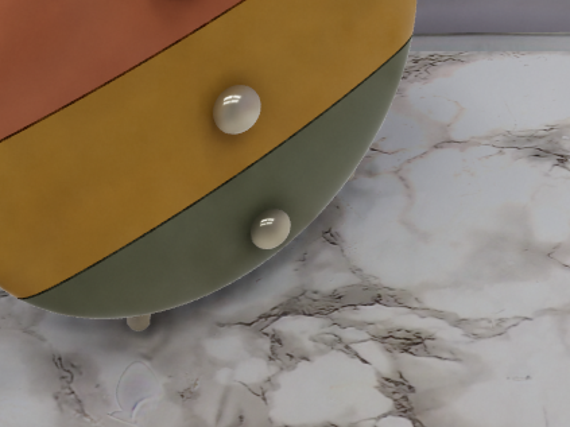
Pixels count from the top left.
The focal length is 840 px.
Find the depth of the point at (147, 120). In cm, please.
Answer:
33.4 centimeters.
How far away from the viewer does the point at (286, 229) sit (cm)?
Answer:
41.3 centimeters.
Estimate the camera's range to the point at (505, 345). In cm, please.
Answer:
41.5 centimeters.
